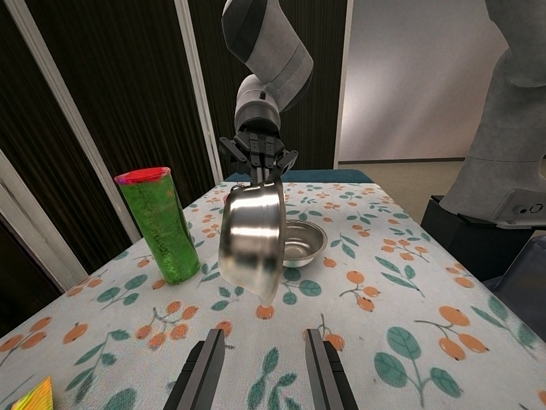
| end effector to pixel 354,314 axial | 13 cm. |
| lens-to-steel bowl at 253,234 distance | 13 cm. |
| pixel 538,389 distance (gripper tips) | 29 cm. |
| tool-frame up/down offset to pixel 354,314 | 10 cm down. |
